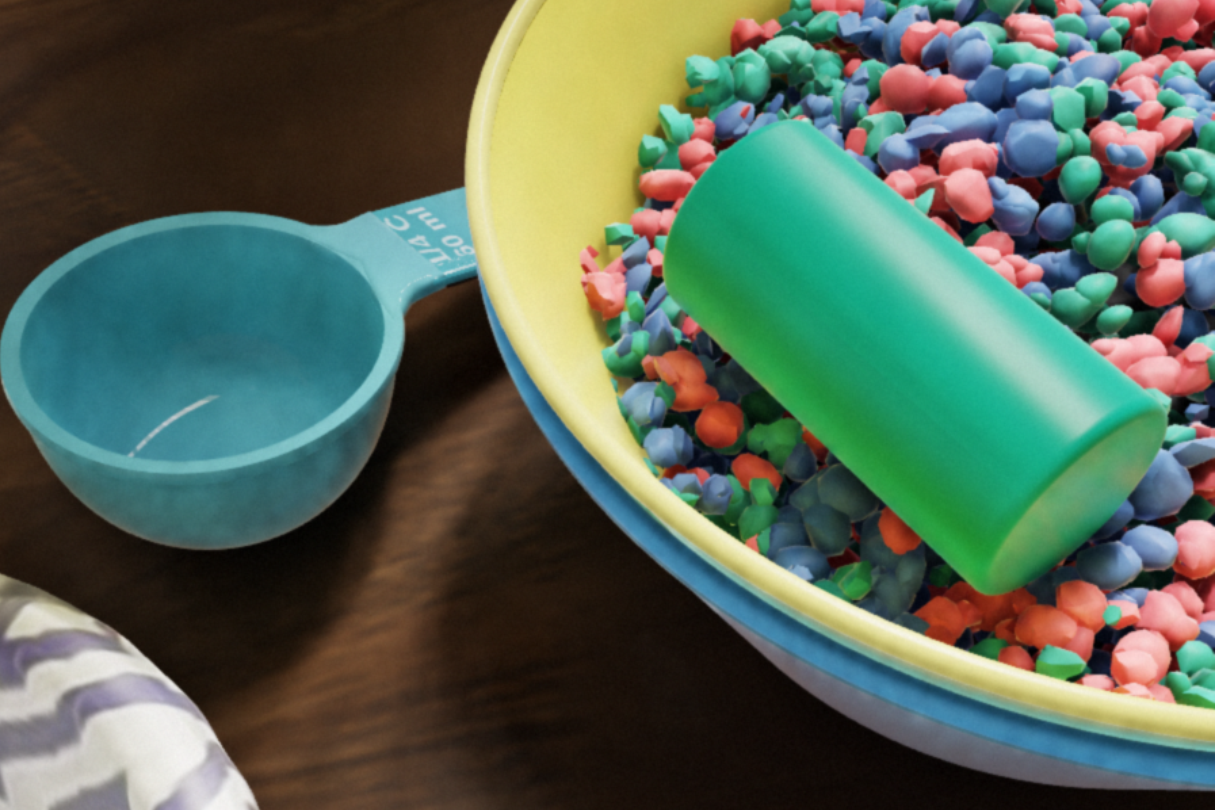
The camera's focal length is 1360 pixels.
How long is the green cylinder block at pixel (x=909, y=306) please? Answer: Roughly 6.5 cm.
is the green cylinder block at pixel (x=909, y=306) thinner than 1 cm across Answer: No.
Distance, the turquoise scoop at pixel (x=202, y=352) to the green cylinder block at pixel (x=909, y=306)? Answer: Roughly 13.7 cm.
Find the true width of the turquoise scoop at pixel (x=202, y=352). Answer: Roughly 5.9 cm.
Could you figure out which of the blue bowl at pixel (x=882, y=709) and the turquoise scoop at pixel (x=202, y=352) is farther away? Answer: The turquoise scoop.
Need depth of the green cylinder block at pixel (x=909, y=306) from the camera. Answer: Roughly 15.6 cm.
